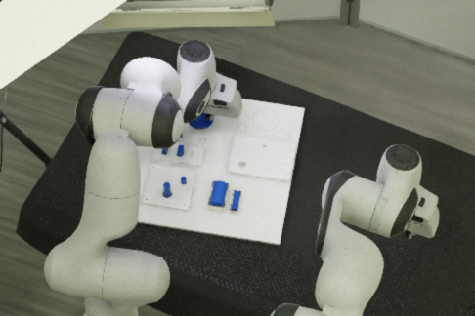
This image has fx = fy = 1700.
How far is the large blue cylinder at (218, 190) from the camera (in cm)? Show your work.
Actual size: about 6.0 cm
Opposite edges: (216, 205), (221, 181)
Size in pixels = sqrt((221 - 216)^2 + (205 - 181)^2) = 25 px
Distance from the camera = focal length * actual size / size in pixels = 1700 * 6.0 / 25 = 408.0 cm
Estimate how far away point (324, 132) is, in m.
4.11
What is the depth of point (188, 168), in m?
4.03
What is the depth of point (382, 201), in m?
3.35
